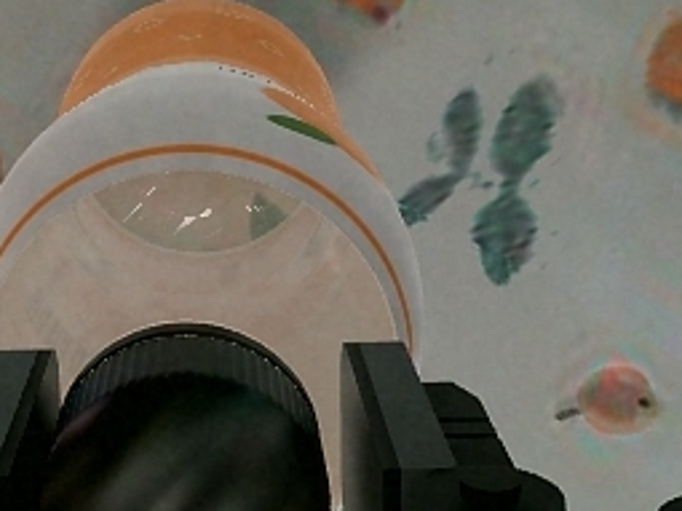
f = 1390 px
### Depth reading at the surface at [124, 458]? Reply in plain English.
Its depth is about 138 mm.

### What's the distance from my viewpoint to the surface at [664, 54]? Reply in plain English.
The surface at [664, 54] sits about 383 mm away.

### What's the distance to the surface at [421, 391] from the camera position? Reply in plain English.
I'd say 143 mm.

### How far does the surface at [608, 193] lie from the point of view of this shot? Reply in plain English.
Close to 392 mm.

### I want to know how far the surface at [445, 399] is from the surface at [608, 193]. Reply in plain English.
Approximately 250 mm.

